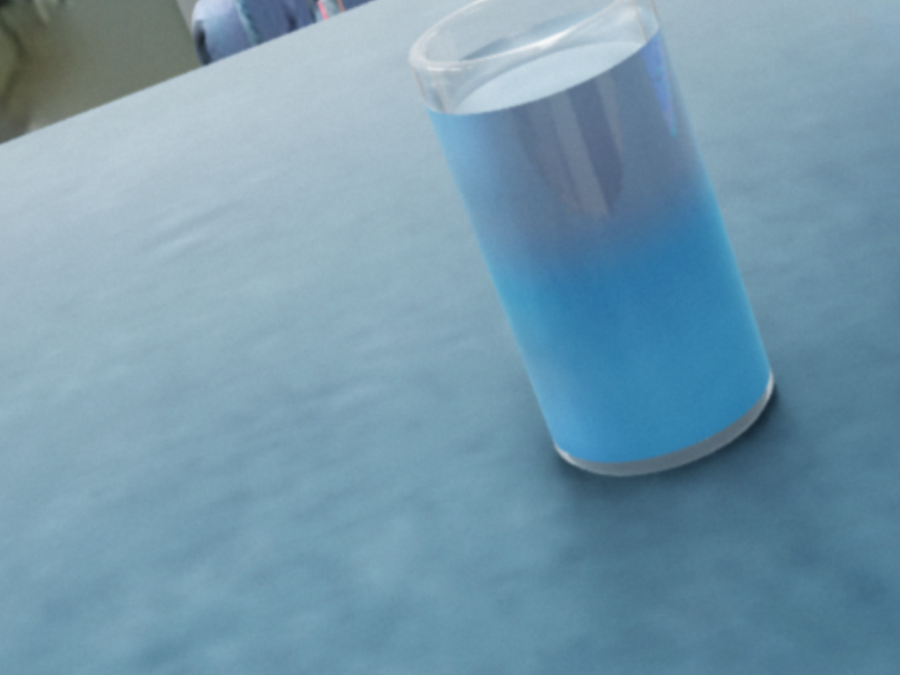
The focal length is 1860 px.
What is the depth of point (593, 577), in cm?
39.4
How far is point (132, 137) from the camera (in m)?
0.85
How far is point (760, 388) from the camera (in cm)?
42.4
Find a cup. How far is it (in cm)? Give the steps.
Position in the image: (560, 174)
Edge pixels: (485, 262), (712, 186)
Size in pixels = sqrt((712 - 485)^2 + (262 - 186)^2) = 239 px
Physical size: about 5.3 cm
Depth = focal length * physical size / size in pixels = 1860 * 5.3 / 239 = 41.2 cm
